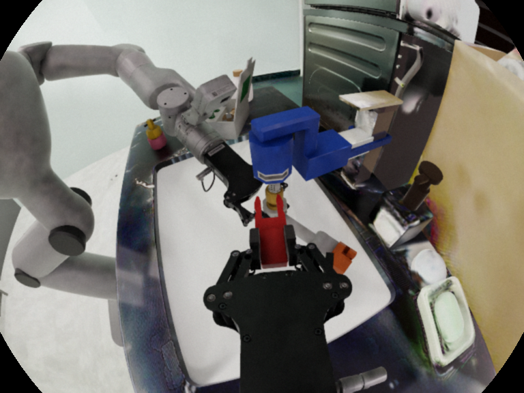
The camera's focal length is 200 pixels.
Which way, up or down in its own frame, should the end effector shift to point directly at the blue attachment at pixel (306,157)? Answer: It's up in the gripper's frame.
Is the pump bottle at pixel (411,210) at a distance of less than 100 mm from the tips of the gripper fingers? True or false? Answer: false
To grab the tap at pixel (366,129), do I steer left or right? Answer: Right, as far as I can tell.
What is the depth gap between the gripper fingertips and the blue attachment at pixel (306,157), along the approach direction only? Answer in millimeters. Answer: It's 84 mm.
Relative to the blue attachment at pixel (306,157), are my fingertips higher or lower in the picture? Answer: In the picture, the fingertips appear lower than the blue attachment at pixel (306,157).
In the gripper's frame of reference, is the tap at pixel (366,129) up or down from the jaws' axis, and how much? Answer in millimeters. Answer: Shift 71 mm up.
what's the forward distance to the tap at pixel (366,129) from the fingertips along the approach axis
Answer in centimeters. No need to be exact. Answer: Looks like 14 cm.
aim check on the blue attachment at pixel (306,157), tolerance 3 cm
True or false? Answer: false
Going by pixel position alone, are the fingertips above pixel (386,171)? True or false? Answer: False.
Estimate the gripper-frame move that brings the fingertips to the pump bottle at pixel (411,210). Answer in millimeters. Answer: Go 196 mm right, 12 mm down and 45 mm forward.
